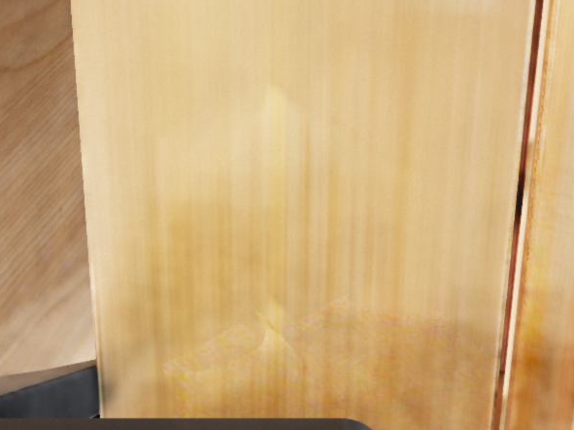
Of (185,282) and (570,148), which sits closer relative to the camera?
(570,148)

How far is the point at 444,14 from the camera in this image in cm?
13.0

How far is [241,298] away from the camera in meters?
0.152

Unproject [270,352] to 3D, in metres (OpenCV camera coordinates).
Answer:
(-0.003, 0.024, 0.153)

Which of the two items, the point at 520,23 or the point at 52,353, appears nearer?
the point at 520,23

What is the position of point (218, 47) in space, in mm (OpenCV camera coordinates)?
(-11, -27, 139)

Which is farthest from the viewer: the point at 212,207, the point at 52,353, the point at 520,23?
the point at 52,353

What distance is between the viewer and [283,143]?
0.464 feet

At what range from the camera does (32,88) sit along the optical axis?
25.1 cm

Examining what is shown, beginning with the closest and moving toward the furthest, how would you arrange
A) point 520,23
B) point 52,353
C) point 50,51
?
point 520,23
point 50,51
point 52,353

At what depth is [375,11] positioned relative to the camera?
13.2 cm

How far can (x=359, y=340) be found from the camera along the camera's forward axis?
0.148 m

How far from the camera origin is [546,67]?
0.421ft

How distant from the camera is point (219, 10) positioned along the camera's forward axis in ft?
0.452

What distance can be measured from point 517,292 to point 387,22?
0.049 metres

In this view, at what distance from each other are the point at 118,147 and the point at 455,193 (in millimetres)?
57

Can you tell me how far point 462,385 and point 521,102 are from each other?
4.9 cm

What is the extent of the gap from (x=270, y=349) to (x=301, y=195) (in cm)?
2.9

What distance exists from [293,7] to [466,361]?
0.211 feet

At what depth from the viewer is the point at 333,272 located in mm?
146

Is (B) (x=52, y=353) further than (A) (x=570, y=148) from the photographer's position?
Yes

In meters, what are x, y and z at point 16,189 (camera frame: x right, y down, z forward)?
(-0.080, -0.007, 0.258)
